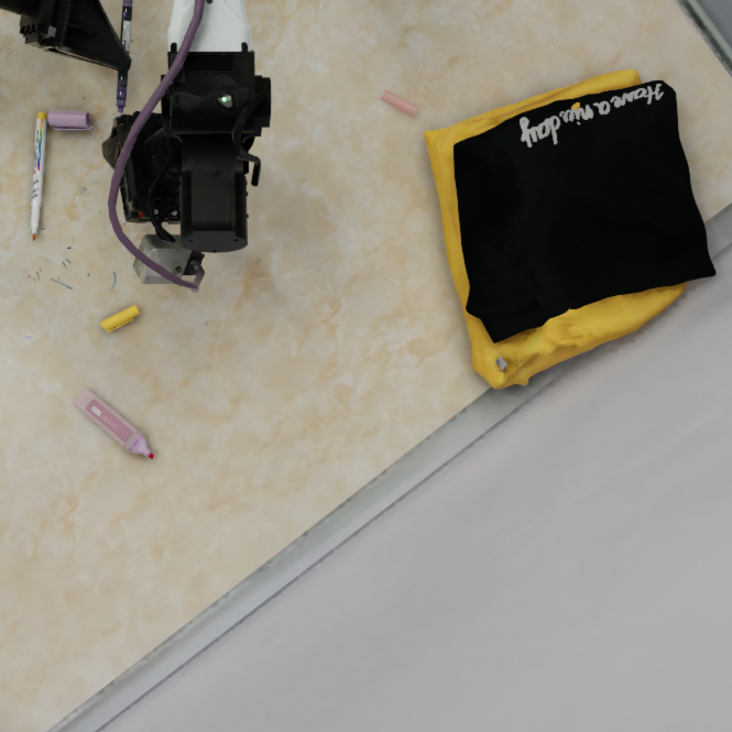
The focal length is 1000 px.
Depth to the black cloth located at (604, 162), please. About 1047 millimeters
Where along the depth axis is the pink marker located at (100, 406), counting from the camera? About 1041 millimeters
Depth of the spot at (684, 126) from the viewer? About 1135 millimeters
So how far away from us is the spot at (131, 627) in this picture? About 1066 millimeters
What is the distance between the camera and the yellow cloth located at (503, 368)? About 1062 millimeters
